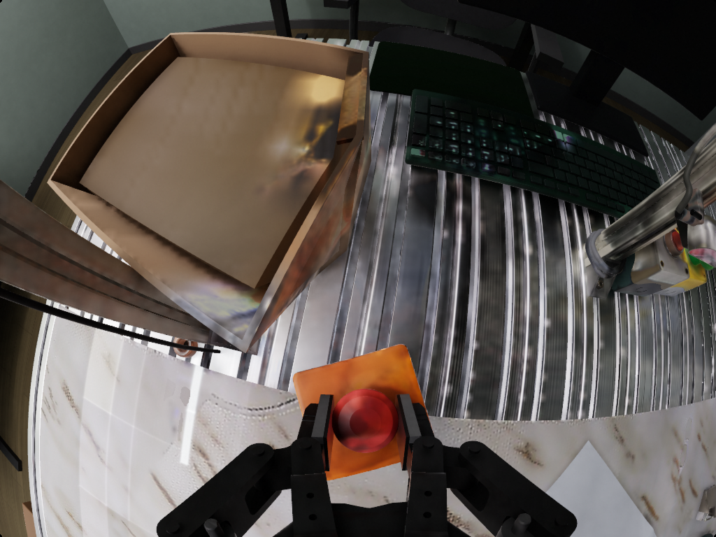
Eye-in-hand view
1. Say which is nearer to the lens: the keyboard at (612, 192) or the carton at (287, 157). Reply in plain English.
Weighing the keyboard at (612, 192) against the carton at (287, 157) for camera distance, the nearer is the carton.
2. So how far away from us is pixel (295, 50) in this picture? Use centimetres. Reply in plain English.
Relative to the camera, pixel (295, 50) sits at a depth of 20.1 centimetres.
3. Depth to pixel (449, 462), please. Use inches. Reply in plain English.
The distance from the camera to pixel (449, 462) is 4.0 inches.
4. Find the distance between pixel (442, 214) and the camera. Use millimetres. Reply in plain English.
Along the camera's viewing axis, pixel (442, 214) is 322 millimetres out.
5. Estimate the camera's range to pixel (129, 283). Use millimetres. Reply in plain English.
Seen from the camera, pixel (129, 283) lies at a depth of 129 millimetres.
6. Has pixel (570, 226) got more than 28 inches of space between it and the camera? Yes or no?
No
